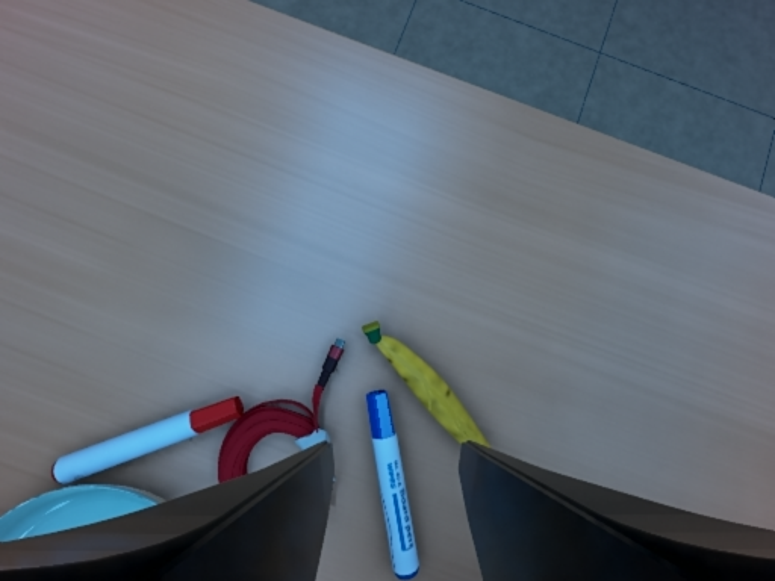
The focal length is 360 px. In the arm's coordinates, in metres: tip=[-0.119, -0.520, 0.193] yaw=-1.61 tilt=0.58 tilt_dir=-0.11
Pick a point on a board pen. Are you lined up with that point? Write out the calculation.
Board pen: pixel (401, 553)
Where the gripper would land: (379, 374)
Error right in the picture ≈ 0.015 m
Error up in the picture ≈ -0.118 m
Picture right, in the arm's axes = (cos(yaw), sin(yaw)) = (cos(-1.61), sin(-1.61)) = (-0.039, -0.999)
Picture up, in the arm's axes = (-sin(yaw), cos(yaw)) = (0.999, -0.039)
Move = error right · picture right + error up · picture up = 0.015 · (-0.039, -0.999) + (-0.118) · (0.999, -0.039) = (-0.118, -0.010) m
Target = tip + move = (-0.119, -0.520) + (-0.118, -0.010) = (-0.237, -0.530) m
Length of the move = √((-0.118)² + (-0.010)²) = 0.118 m
Lined up (within 0.02 m)? 0.118 ≥ 0.02, so no
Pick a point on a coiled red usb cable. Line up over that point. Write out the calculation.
Coiled red usb cable: pixel (241, 442)
Where the gripper would land: (379, 374)
Error right in the picture ≈ -0.098 m
Error up in the picture ≈ -0.046 m
Picture right, in the arm's axes = (cos(yaw), sin(yaw)) = (cos(-1.61), sin(-1.61)) = (-0.039, -0.999)
Picture up, in the arm's axes = (-sin(yaw), cos(yaw)) = (0.999, -0.039)
Move = error right · picture right + error up · picture up = -0.098 · (-0.039, -0.999) + (-0.046) · (0.999, -0.039) = (-0.042, 0.100) m
Target = tip + move = (-0.119, -0.520) + (-0.042, 0.100) = (-0.161, -0.420) m
Length of the move = √((-0.042)² + 0.100²) = 0.108 m
Lined up before moving (within 0.02 m)? 0.108 ≥ 0.02, so no
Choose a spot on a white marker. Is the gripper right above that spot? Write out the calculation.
White marker: pixel (77, 460)
Where the gripper would land: (379, 374)
Error right in the picture ≈ -0.204 m
Error up in the picture ≈ -0.054 m
Picture right, in the arm's axes = (cos(yaw), sin(yaw)) = (cos(-1.61), sin(-1.61)) = (-0.039, -0.999)
Picture up, in the arm's axes = (-sin(yaw), cos(yaw)) = (0.999, -0.039)
Move = error right · picture right + error up · picture up = -0.204 · (-0.039, -0.999) + (-0.054) · (0.999, -0.039) = (-0.046, 0.206) m
Target = tip + move = (-0.119, -0.520) + (-0.046, 0.206) = (-0.165, -0.314) m
Length of the move = √((-0.046)² + 0.206²) = 0.211 m
Lined up (within 0.02 m)? 0.211 ≥ 0.02, so no
